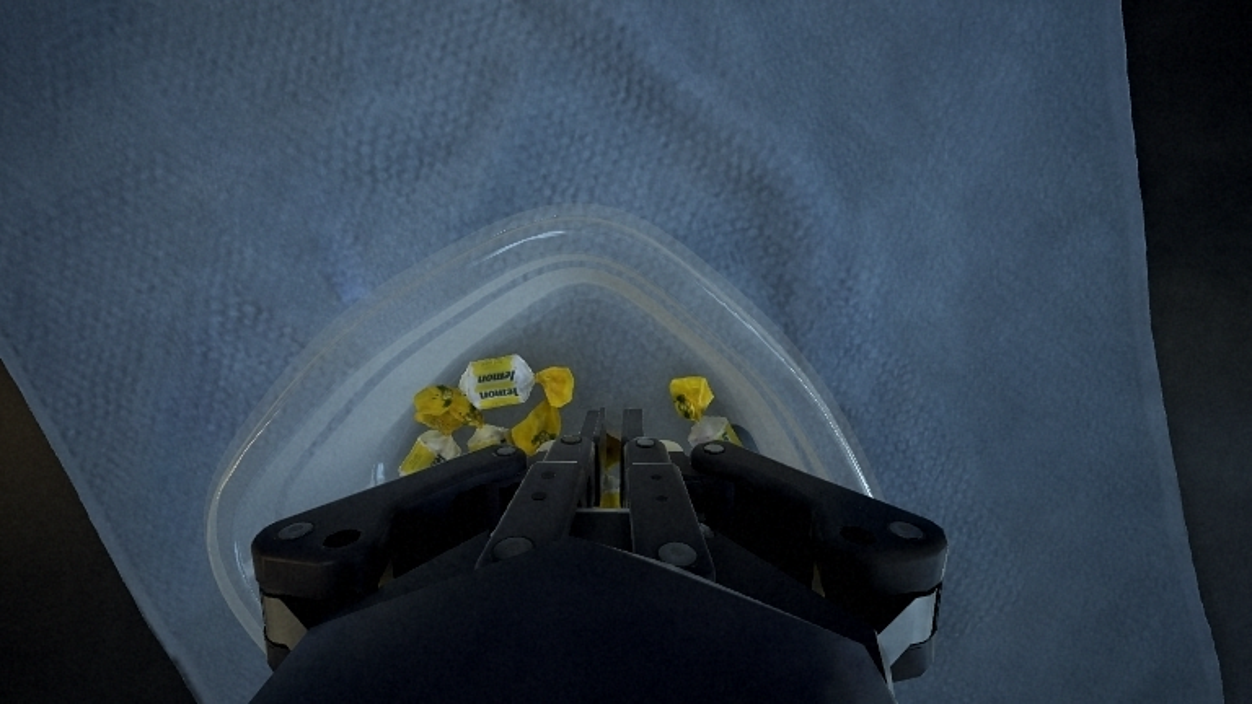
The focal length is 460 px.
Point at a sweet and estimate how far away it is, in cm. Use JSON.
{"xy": [483, 380], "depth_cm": 15.9}
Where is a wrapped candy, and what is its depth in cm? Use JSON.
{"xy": [693, 390], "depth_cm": 16.5}
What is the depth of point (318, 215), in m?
0.161
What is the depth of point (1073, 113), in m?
0.158
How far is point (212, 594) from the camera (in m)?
0.191
